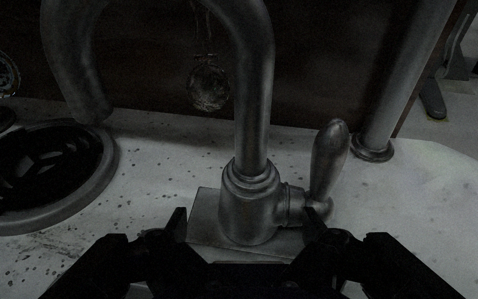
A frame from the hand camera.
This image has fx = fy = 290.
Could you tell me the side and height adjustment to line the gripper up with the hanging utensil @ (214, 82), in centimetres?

left 2.4, up 9.4

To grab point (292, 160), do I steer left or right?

right

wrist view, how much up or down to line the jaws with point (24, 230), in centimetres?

down 2.1

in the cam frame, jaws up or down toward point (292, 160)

up

